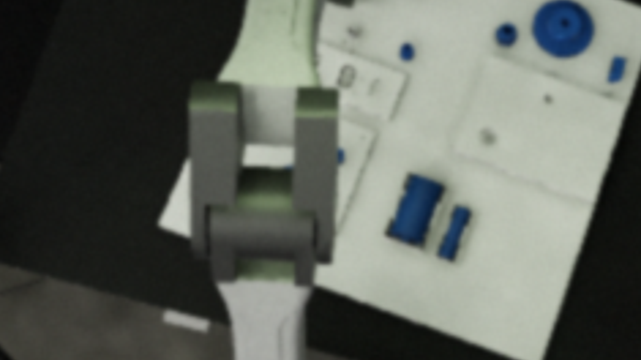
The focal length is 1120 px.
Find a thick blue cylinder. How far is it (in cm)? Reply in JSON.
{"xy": [421, 200], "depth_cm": 105.3}
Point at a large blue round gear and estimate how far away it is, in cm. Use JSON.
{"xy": [555, 28], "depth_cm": 112.0}
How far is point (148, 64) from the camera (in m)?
1.104
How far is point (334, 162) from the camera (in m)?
0.695
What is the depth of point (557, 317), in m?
1.076
